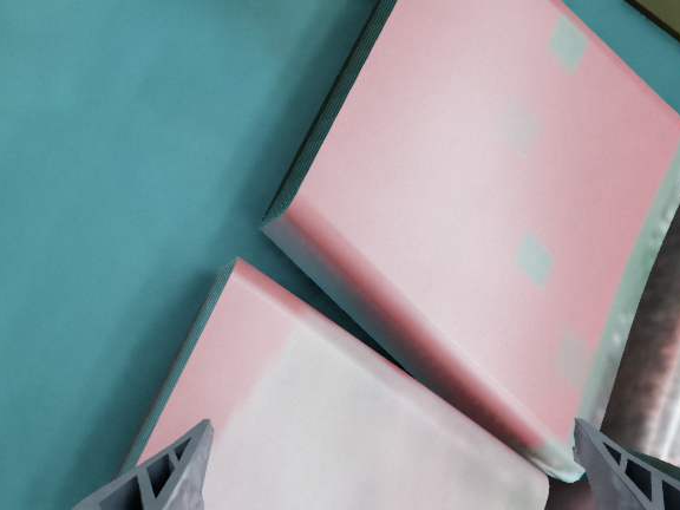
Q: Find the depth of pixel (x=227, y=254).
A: 0.298 m
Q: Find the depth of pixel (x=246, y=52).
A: 0.310 m
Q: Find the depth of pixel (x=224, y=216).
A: 0.300 m
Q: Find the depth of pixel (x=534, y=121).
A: 0.258 m
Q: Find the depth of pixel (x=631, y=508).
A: 0.133 m
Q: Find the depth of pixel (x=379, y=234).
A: 0.239 m
